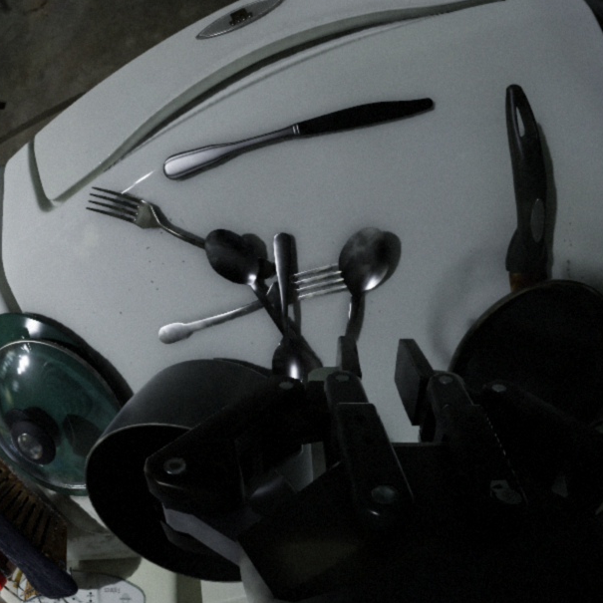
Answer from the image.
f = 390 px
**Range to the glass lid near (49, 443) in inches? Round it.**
12 inches

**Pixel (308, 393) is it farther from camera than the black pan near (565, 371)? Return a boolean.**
false

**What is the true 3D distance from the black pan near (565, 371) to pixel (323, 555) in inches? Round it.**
15 inches

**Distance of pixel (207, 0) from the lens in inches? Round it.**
39 inches

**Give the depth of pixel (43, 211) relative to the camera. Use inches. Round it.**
13 inches

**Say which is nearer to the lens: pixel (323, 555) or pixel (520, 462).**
pixel (323, 555)

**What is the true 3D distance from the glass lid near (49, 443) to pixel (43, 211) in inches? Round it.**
9 inches

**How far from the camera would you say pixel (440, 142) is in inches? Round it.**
11 inches

